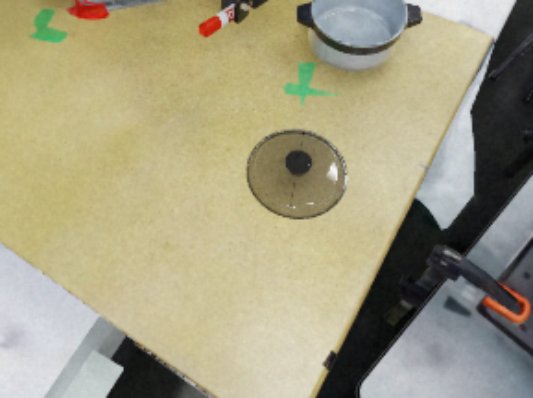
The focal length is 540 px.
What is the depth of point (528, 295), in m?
0.564
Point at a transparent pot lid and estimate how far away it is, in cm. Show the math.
Position in the image: (284, 185)
Opposite edges: (245, 174), (348, 174)
Apparent span = 348 - 245 = 103 px
True span ≈ 12.4 cm
Distance from the camera = focal length * true span / apparent span = 540 * 12.4 / 103 = 65.0 cm
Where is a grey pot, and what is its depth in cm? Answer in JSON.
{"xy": [362, 19], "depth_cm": 78.4}
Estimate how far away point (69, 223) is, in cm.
66.4
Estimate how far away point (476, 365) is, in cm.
54.7
